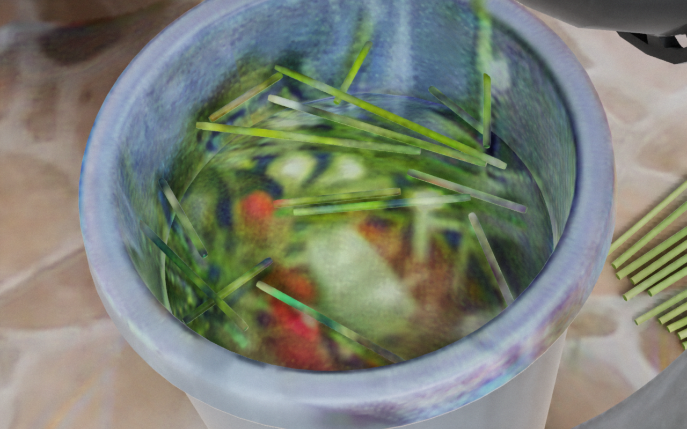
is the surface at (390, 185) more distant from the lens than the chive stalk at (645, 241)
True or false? false
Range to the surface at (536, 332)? 1031 mm
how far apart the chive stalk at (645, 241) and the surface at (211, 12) 352 mm
